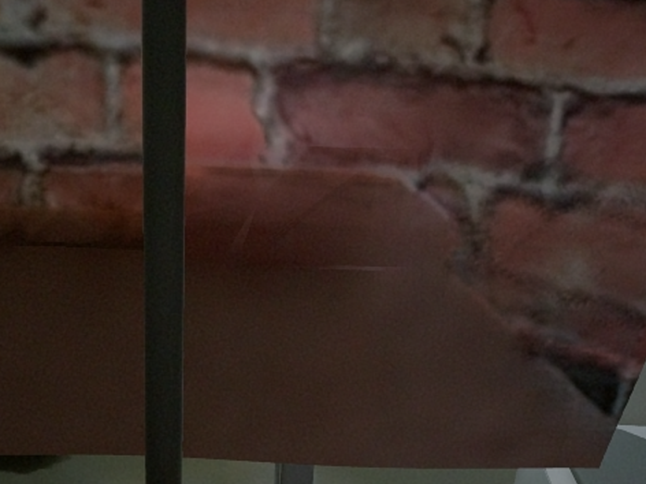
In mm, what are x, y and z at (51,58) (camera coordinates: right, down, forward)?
(-176, -120, 584)

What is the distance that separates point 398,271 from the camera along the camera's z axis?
63.6 cm

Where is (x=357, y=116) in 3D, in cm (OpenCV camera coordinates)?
(2.3, -8.4, 60.3)

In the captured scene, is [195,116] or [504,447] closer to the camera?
[195,116]

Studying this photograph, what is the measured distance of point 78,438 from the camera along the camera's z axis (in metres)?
0.675

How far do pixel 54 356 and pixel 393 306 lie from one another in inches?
9.78

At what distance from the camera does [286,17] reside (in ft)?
1.926

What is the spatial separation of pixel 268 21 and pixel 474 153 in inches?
6.48

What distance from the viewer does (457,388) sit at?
26.47 inches

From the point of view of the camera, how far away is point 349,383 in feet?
2.179

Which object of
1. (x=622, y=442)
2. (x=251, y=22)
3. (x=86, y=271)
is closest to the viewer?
(x=251, y=22)

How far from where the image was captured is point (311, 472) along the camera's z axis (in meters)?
1.080

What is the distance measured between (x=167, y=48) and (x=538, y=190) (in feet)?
0.947

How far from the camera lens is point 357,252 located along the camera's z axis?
2.041 feet

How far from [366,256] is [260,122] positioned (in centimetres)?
11.8

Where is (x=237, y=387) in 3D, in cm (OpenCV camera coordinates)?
(-6.3, 10.8, 66.3)

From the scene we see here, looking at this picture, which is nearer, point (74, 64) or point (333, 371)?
point (74, 64)

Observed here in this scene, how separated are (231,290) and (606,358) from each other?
0.943 feet

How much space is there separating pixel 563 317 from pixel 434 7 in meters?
0.245

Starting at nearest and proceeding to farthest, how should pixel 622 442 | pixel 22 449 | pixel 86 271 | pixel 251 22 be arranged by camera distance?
pixel 251 22 < pixel 86 271 < pixel 22 449 < pixel 622 442

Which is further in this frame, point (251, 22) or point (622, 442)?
point (622, 442)

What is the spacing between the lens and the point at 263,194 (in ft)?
1.974

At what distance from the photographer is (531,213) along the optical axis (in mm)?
632
